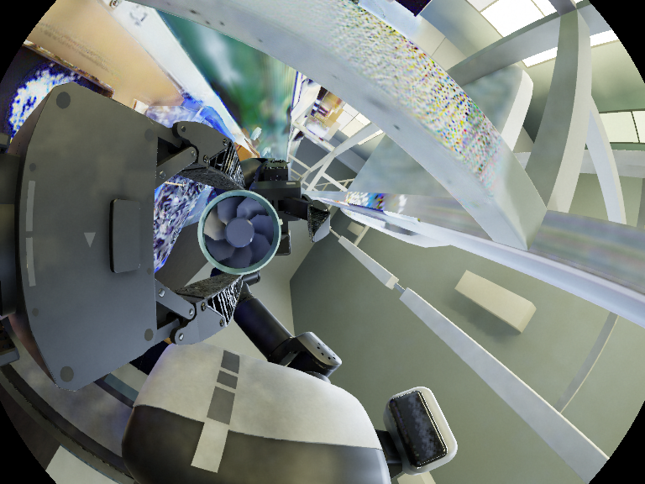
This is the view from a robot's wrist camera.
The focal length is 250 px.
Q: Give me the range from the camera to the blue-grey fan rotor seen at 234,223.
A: 182 mm
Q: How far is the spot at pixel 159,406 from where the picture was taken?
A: 164 mm
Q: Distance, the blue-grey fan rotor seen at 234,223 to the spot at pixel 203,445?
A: 206 mm
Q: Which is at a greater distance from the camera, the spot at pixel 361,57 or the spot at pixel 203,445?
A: the spot at pixel 203,445
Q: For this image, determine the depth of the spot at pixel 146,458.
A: 122 mm
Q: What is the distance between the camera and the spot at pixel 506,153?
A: 116 mm
